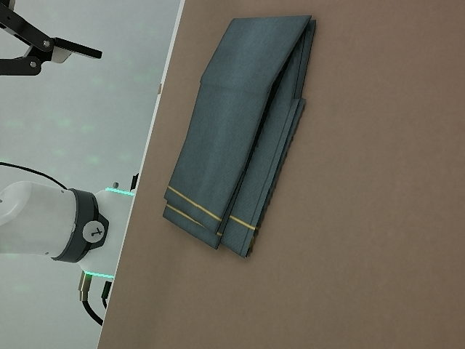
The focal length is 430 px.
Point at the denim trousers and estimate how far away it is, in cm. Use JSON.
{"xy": [273, 71], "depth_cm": 41.9}
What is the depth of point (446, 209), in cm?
28.5
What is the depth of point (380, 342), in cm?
29.7
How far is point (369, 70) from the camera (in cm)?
36.1
